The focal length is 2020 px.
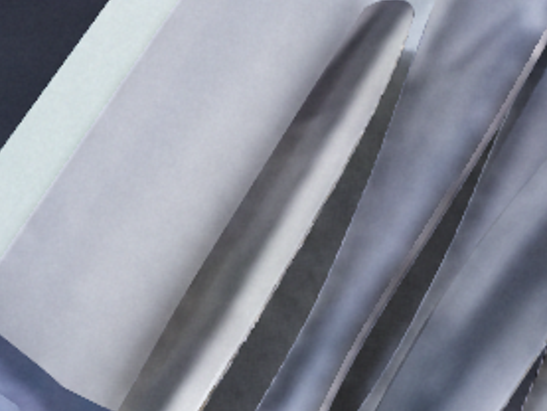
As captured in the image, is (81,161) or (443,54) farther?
(443,54)

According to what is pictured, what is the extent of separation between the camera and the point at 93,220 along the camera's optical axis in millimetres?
243

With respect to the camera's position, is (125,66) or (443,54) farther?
(443,54)

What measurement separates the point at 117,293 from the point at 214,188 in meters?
0.03

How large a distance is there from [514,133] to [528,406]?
5.1 centimetres

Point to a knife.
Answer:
(496, 44)

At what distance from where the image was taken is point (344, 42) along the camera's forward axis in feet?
0.98

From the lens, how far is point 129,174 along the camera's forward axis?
250 mm

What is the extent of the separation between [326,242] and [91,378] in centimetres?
4.7

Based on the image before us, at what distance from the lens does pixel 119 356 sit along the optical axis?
0.25 m

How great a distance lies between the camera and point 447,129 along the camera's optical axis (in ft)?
0.92

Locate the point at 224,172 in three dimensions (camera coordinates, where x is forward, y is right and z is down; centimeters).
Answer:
(27.3, -0.7, -0.4)

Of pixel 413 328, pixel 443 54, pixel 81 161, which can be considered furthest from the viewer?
pixel 443 54

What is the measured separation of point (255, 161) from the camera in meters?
0.28

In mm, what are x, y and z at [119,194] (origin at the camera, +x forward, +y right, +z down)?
(248, -19, -1)

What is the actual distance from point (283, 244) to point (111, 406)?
3.1 cm

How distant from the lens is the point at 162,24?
9.92 inches

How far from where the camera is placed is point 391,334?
269 millimetres
